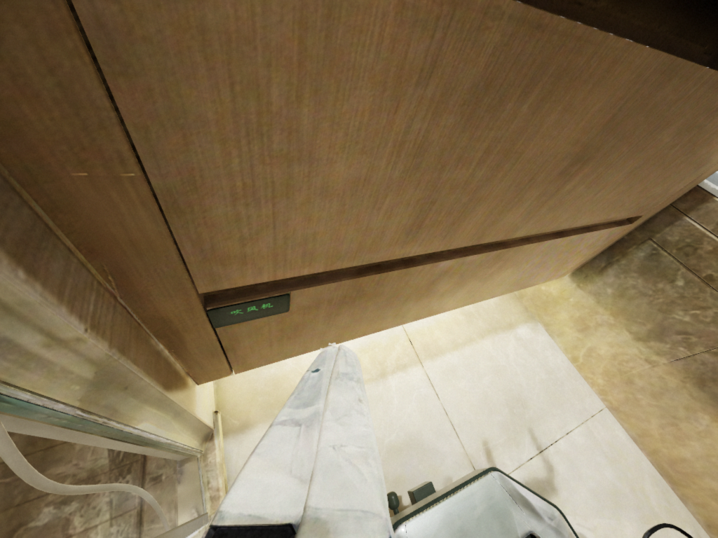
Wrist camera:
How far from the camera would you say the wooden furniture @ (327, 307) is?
Looks like 17 in.
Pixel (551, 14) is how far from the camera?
Depth: 8 in.
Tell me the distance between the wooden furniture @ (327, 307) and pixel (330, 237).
Around 7 in, point to point.
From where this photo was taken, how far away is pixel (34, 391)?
Roughly 7 in.
